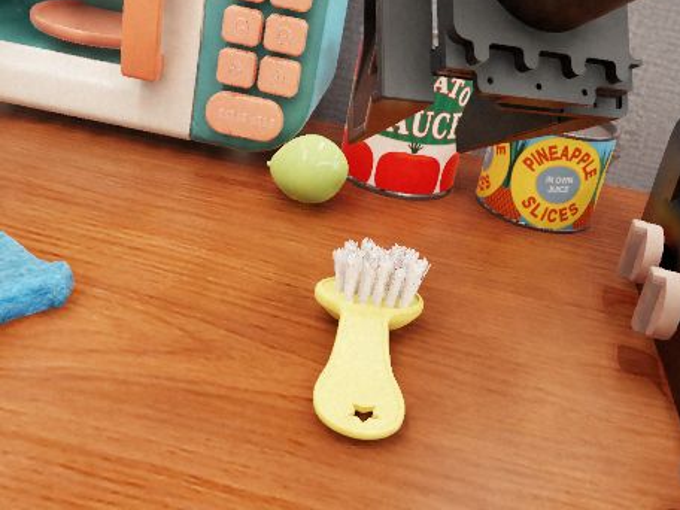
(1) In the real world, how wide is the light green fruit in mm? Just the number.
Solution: 34
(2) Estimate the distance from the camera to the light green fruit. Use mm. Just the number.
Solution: 403
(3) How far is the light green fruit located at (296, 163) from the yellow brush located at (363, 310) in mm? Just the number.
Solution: 117
